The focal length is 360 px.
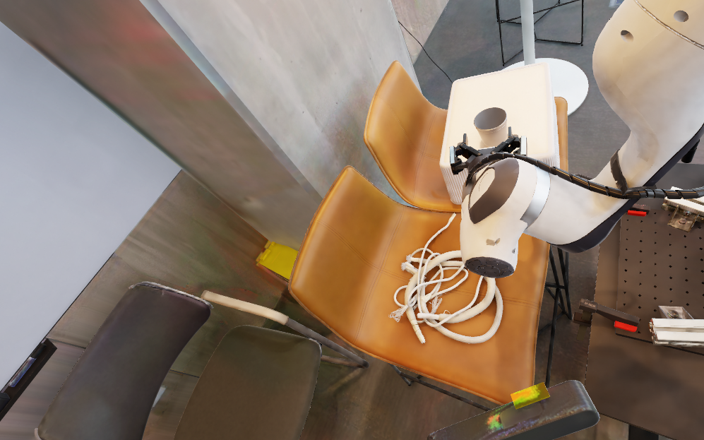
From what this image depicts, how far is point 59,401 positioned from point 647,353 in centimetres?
146.8

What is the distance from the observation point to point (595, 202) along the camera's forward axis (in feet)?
1.467

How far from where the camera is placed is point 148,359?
125.4 cm

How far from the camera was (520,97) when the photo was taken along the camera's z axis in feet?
2.993

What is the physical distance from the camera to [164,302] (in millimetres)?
1271

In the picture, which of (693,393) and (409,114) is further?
(409,114)

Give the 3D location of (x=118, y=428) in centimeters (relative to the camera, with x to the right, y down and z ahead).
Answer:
(-68.9, 61.7, 117.8)

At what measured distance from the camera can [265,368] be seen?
131.9cm

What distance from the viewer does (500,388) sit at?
2.445 ft

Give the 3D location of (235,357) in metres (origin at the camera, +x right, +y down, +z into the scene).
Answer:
(-0.419, 0.500, 1.398)

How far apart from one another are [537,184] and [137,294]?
1.239 metres

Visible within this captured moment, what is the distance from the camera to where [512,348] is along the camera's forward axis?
78.9 cm

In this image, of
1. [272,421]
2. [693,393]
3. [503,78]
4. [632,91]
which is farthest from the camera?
[272,421]

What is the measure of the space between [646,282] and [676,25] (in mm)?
643

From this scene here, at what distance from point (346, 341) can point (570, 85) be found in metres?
1.949

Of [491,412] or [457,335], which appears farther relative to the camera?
[457,335]

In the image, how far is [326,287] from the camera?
0.857 meters

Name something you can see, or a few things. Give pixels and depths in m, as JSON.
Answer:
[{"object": "brown leather chair", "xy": [365, 228], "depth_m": 0.972}, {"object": "thick white rope", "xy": [459, 318], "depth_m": 0.866}]
